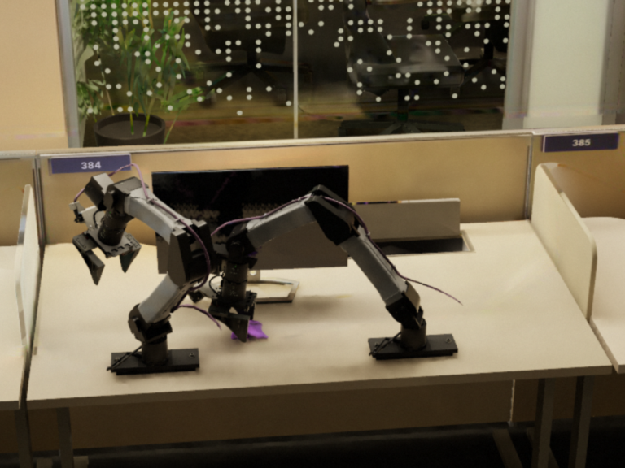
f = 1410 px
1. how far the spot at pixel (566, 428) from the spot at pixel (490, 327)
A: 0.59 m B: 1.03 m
B
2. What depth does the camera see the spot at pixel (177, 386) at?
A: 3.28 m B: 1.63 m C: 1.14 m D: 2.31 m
A
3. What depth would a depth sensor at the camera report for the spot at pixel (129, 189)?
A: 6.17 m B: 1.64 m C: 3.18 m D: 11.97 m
C
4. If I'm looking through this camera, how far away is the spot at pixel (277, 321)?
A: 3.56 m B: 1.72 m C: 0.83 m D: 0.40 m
A
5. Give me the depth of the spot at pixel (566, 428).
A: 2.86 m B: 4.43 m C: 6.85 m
B
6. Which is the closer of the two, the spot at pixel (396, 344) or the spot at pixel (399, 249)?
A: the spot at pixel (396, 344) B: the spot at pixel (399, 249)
A
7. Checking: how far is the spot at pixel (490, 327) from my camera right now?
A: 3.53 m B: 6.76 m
A
